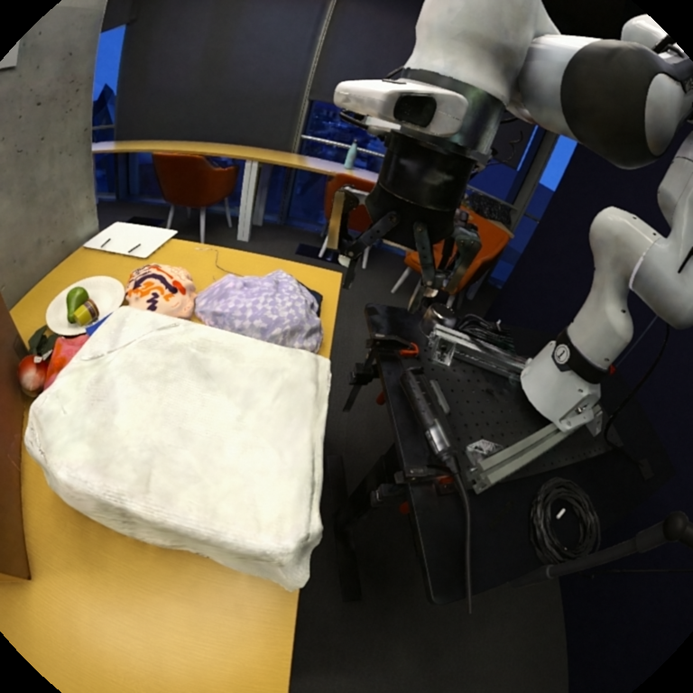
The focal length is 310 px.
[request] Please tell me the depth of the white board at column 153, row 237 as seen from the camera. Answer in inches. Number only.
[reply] 33.3
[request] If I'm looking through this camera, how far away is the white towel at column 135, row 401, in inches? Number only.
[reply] 12.0
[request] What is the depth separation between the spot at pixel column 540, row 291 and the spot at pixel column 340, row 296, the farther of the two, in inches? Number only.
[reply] 17.9
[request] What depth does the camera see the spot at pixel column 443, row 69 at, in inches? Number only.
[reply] 5.5
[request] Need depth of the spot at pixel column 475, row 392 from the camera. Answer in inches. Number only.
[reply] 21.9
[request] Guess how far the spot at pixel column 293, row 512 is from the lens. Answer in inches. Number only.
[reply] 10.9
